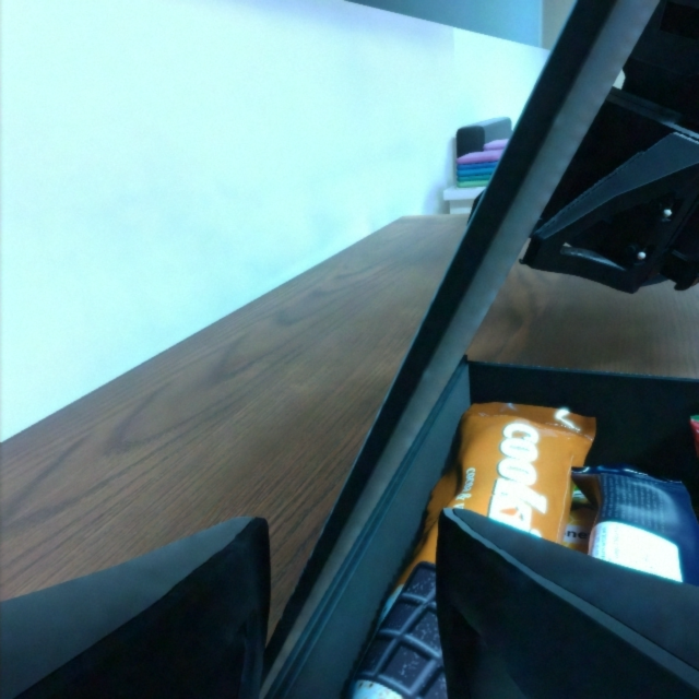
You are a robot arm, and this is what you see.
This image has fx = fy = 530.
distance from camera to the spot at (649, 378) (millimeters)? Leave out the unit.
224
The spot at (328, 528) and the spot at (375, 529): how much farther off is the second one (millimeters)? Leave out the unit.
108
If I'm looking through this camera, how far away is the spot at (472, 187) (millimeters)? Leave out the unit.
1323
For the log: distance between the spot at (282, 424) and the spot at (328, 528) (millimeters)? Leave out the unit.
335
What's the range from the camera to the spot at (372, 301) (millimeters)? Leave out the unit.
610
